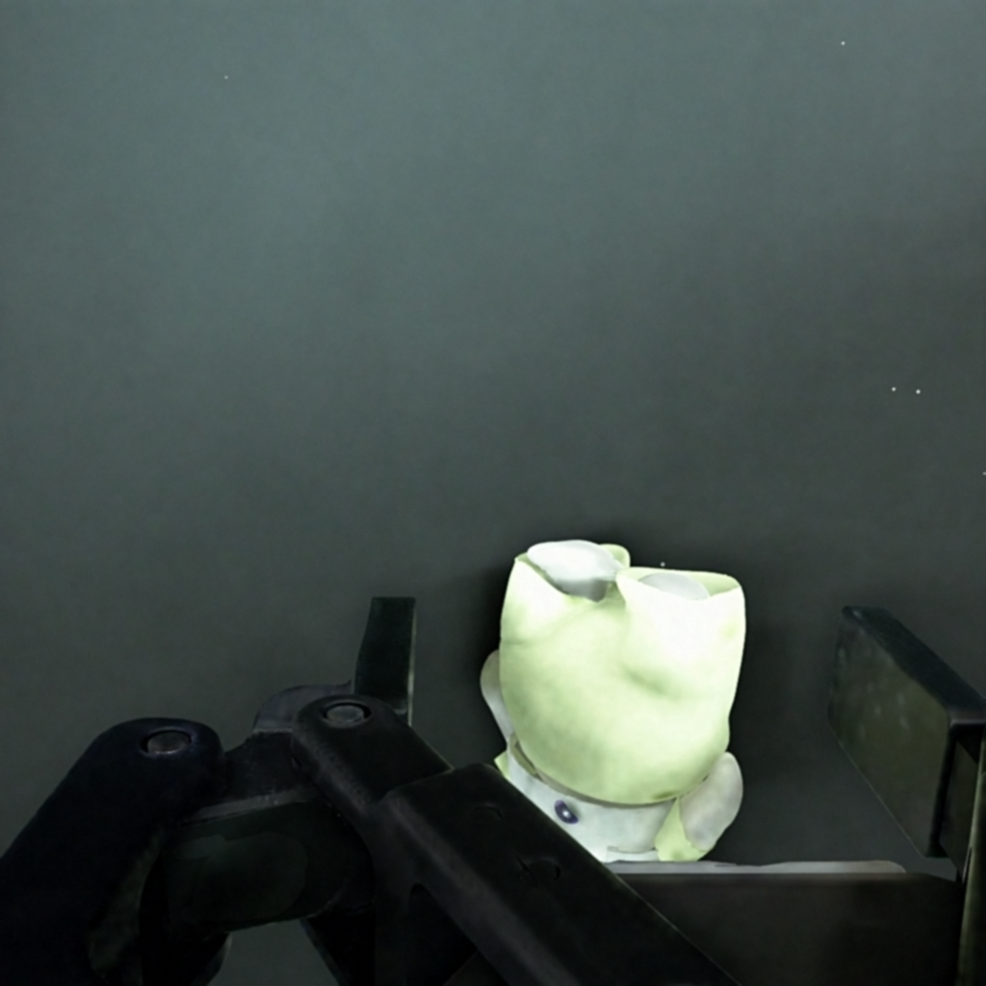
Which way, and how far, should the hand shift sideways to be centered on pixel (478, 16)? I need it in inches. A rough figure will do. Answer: Left 1 inch.
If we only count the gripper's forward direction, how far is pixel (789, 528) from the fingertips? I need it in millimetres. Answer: 14 millimetres.
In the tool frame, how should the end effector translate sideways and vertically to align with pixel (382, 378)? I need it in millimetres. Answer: You'd move 38 millimetres left and 41 millimetres up.
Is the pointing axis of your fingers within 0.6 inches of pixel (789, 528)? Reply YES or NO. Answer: NO.
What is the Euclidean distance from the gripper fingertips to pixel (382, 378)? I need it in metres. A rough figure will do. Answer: 0.06 metres.
